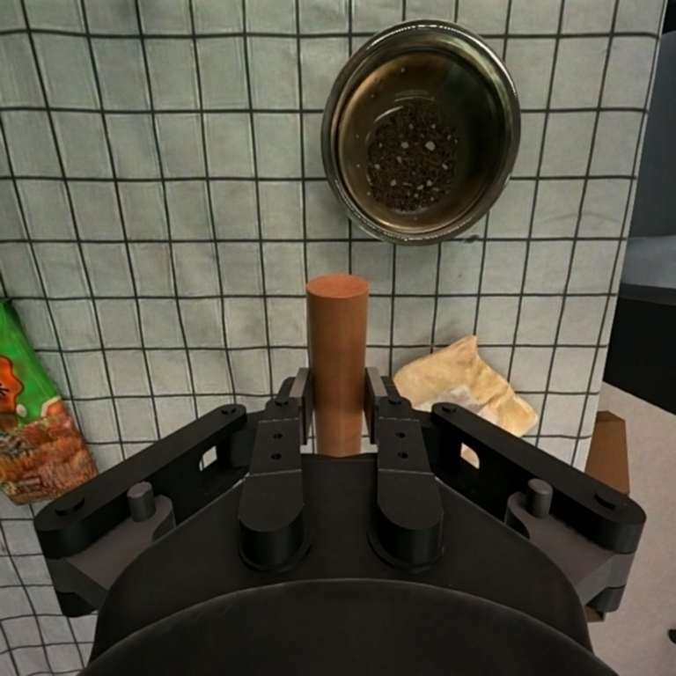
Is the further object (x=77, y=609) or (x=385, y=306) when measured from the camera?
(x=385, y=306)

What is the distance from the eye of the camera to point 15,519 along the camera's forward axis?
33.2cm

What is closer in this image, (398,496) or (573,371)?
(398,496)

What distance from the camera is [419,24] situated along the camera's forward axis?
0.621 ft

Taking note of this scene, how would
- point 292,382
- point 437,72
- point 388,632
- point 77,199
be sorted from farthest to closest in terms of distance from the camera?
point 77,199
point 437,72
point 292,382
point 388,632

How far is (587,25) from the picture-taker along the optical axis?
225 millimetres

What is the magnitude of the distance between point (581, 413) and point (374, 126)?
32.3cm

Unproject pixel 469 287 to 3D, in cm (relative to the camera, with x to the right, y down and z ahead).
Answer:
(11.6, -4.5, 27.3)

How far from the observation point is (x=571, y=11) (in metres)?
0.22

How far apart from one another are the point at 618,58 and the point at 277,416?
349 millimetres

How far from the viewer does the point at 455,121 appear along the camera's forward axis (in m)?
0.23

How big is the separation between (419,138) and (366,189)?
5.3cm

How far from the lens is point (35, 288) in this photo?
0.875ft

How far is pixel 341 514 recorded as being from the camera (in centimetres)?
6.7

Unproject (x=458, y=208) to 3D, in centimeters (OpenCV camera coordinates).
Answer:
(9.0, -9.7, 23.1)

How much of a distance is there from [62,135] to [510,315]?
394 millimetres

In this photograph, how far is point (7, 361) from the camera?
263 millimetres
